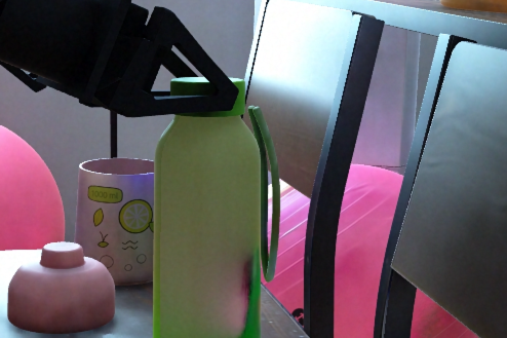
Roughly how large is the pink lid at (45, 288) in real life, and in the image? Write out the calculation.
Real span: about 10.5 cm
Edges: (8, 288), (114, 288)
Apparent span = 114 - 8 = 106 px
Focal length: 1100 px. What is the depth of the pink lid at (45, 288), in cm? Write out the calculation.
Depth = focal length * real span / apparent span = 1100 * 10.5 / 106 = 109.0 cm
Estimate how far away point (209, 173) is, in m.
0.684
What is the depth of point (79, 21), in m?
0.637
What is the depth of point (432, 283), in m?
0.834
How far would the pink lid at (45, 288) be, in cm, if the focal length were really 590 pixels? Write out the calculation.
Depth = focal length * real span / apparent span = 590 * 10.5 / 106 = 58.4 cm
